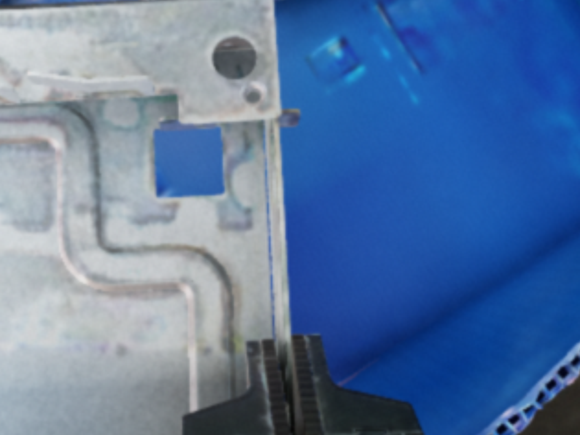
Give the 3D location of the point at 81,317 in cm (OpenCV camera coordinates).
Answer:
(-4.2, 2.0, 17.4)

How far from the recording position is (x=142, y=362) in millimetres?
172

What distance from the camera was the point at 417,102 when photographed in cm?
30.4

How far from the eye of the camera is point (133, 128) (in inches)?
7.25

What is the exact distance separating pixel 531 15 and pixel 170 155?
0.129 m

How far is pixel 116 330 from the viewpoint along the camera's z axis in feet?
0.569

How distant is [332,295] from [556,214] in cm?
7.8

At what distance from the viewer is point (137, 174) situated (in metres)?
0.182

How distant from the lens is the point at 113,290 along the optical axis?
0.575 feet

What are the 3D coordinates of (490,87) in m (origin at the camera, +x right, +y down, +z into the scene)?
(0.066, -0.042, 0.306)

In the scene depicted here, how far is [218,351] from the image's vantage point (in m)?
0.173

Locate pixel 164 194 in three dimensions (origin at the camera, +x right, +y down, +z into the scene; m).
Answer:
(-0.042, -0.007, 0.293)

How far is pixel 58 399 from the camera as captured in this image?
0.556 feet

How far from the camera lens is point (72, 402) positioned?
16.9cm
